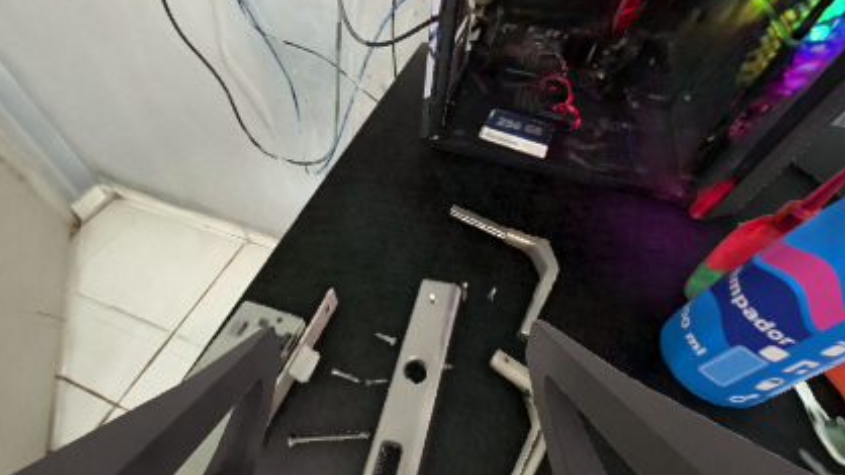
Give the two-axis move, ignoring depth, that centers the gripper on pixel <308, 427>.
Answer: left 5.8 cm and down 14.2 cm
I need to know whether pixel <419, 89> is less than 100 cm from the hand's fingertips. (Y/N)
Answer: Y
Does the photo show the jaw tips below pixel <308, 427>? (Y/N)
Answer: N
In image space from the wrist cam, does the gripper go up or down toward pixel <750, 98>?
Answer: up
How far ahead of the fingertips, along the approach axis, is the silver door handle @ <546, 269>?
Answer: 16.7 cm
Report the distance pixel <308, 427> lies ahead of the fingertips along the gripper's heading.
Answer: 6.9 cm
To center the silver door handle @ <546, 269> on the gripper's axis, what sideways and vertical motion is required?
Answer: right 11.3 cm and down 8.4 cm
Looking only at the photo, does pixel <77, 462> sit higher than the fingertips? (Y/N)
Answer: N
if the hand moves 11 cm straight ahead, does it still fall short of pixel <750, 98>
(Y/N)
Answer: Y
